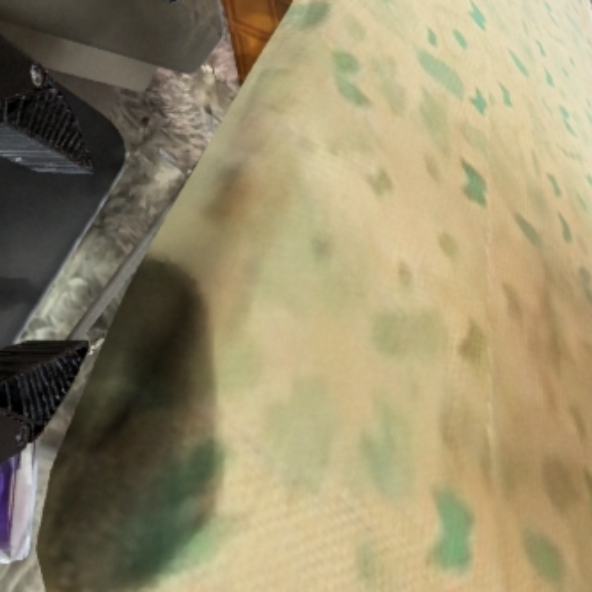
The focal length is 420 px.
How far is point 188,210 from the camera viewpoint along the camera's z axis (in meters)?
0.087

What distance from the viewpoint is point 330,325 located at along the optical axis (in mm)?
96

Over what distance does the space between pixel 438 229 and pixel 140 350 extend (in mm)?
99

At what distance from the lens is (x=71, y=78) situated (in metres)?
0.835

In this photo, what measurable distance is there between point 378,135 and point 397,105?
0.021 meters

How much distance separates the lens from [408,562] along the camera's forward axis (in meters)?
0.094

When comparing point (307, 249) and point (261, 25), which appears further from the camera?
point (261, 25)

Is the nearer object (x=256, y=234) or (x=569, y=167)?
(x=256, y=234)

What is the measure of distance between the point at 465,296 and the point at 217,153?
8.5 cm

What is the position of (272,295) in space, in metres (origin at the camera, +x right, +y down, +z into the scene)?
(-0.005, 0.000, 0.087)

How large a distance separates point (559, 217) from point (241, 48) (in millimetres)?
1310

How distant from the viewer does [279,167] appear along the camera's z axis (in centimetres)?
9.7

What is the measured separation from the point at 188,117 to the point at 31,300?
0.719 m

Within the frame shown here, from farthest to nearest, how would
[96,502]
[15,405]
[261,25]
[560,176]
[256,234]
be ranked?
[261,25]
[560,176]
[15,405]
[256,234]
[96,502]

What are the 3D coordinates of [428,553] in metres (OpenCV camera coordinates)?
(0.026, 0.053, 0.099)

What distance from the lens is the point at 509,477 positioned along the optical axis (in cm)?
12.6

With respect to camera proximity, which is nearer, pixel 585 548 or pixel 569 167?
pixel 585 548

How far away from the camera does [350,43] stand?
0.131 metres

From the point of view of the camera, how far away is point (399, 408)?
0.104 meters

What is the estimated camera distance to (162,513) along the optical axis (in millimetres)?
64

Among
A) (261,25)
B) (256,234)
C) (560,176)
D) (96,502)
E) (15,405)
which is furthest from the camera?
(261,25)

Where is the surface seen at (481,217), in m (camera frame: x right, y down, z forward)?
(0.063, -0.028, 0.156)

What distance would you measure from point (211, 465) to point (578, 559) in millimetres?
121
